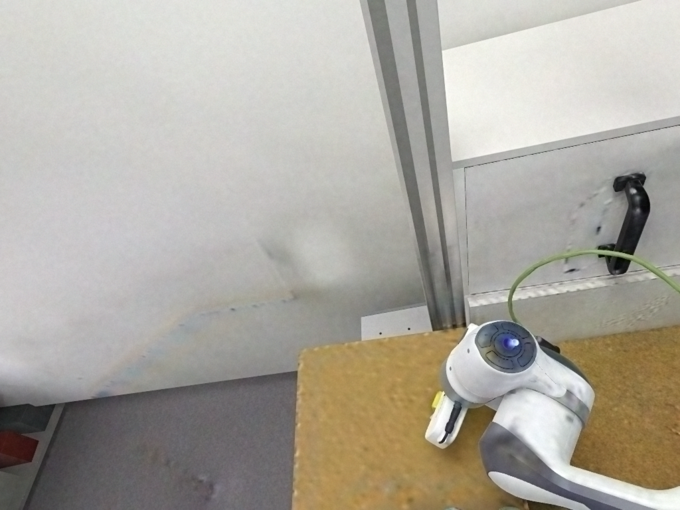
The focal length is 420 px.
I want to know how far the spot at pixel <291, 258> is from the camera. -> The scene depth at the spot at pixel <291, 258> is 55.2in.
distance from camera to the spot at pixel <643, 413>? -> The depth of the spot at pixel <643, 413> is 35.9in.
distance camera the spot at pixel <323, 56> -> The spot at pixel <323, 56> has a depth from the camera of 34.8in.
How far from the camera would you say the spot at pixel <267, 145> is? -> The distance between the camera and the spot at pixel <267, 145> comes out to 41.5in.
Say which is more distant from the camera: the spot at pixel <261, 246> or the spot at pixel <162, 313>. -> When the spot at pixel <261, 246> and the spot at pixel <162, 313> are compared by camera distance, the farther is the spot at pixel <162, 313>.
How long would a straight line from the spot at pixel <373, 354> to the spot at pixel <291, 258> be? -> Between the spot at pixel <373, 354> and the spot at pixel <291, 258>, the distance is 22.2in.
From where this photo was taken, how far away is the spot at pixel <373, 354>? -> The scene depth at the spot at pixel <373, 354> is 37.0in.
